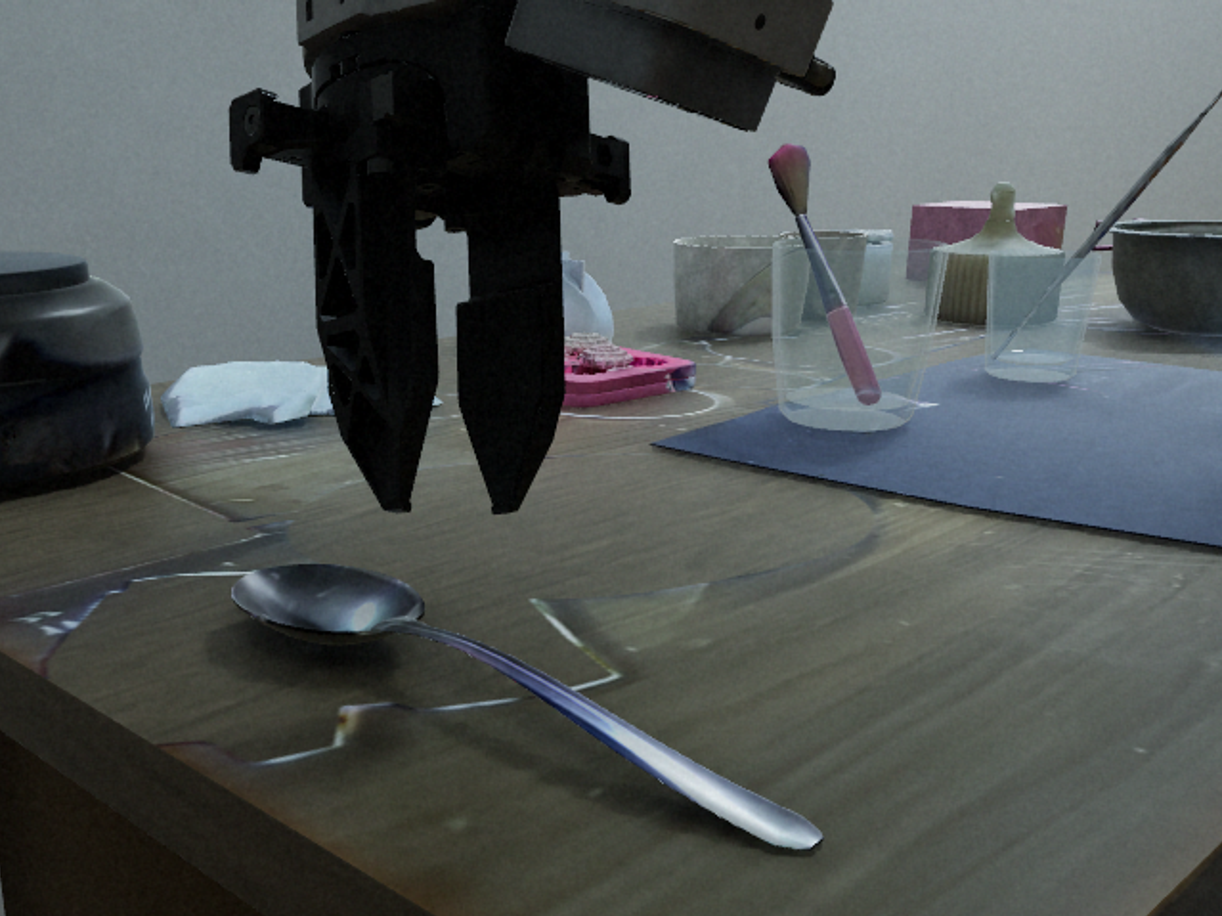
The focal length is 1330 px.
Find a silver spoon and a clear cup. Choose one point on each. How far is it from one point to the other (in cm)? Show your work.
Silver spoon: at (261, 595), depth ≈ 36.3 cm
Clear cup: at (869, 301), depth ≈ 53.9 cm
Difference in the image plane ≈ 25.2 cm
Depth difference = 53.9 − 36.3 = 17.6 cm
Total distance = √(difference in the image plane² + depth difference²) = √(25.2² + 17.6²) = 30.7 cm
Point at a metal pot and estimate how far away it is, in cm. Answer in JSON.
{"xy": [1213, 283], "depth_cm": 77.6}
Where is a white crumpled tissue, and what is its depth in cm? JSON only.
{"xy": [293, 385], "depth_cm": 63.7}
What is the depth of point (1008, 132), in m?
1.903
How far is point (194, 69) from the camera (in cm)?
100.4
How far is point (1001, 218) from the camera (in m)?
0.868
